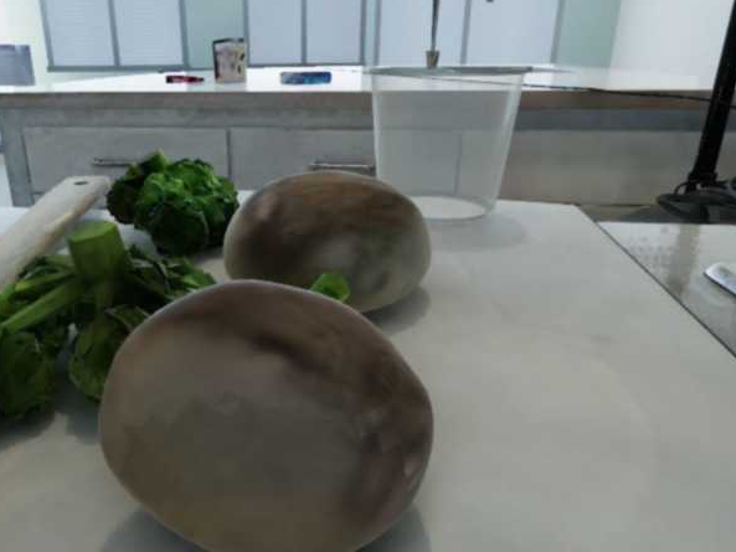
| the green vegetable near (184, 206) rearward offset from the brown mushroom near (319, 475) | 0.129 metres |
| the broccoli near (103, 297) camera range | 0.117 metres |
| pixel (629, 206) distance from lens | 1.325 metres |
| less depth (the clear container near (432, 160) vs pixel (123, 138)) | the clear container near (432, 160) |
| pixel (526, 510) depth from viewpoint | 0.104 metres |
